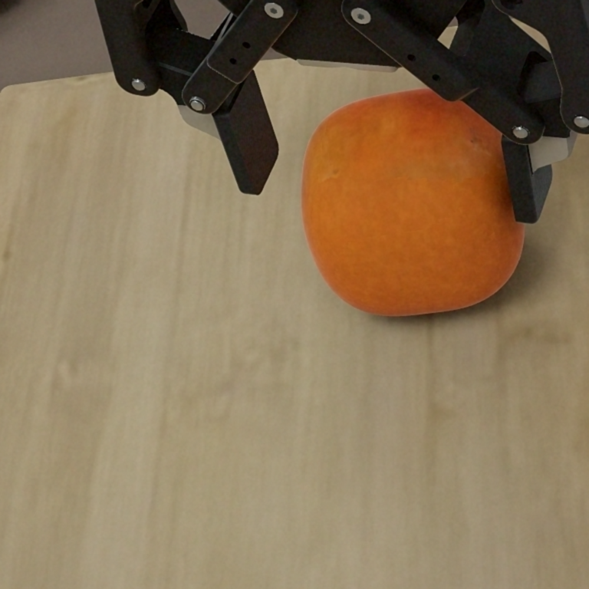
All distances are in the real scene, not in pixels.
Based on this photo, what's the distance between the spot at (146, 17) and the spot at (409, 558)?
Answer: 0.177 m
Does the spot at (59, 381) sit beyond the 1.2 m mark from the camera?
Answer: No
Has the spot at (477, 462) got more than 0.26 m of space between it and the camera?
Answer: Yes
